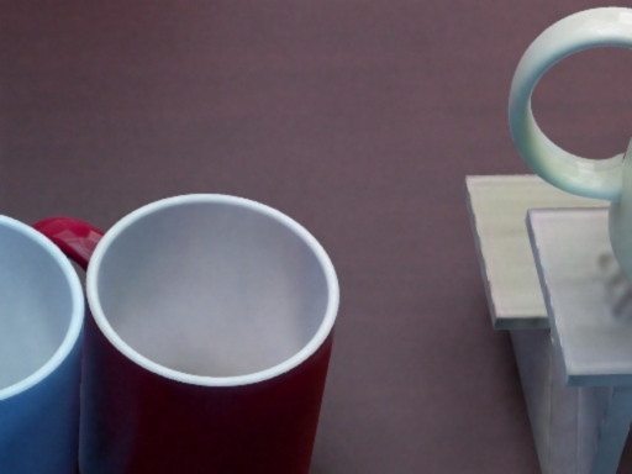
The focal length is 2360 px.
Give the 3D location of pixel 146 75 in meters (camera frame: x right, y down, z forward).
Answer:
(-0.068, -0.064, 0.941)

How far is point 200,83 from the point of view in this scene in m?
0.941

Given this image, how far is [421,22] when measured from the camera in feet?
3.212

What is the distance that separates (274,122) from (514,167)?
0.096 meters

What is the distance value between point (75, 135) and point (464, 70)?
163 mm

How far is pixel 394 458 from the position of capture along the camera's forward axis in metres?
0.825

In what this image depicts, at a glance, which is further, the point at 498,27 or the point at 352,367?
the point at 498,27

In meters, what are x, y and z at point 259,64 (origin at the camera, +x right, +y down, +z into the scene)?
(-0.023, -0.069, 0.952)

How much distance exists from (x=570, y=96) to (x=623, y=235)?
263 mm

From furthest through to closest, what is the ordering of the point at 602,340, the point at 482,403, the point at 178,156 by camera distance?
the point at 178,156 → the point at 482,403 → the point at 602,340

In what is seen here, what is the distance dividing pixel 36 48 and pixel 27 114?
1.46 inches

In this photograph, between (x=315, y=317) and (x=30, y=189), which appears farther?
(x=30, y=189)

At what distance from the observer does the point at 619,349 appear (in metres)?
0.725

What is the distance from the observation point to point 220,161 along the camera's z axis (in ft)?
2.997

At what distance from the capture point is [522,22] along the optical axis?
98.6 centimetres

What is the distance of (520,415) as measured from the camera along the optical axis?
844 millimetres

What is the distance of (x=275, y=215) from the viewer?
767mm

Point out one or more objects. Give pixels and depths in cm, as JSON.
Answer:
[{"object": "pale yellow mug", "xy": [556, 172], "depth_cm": 70.4}]
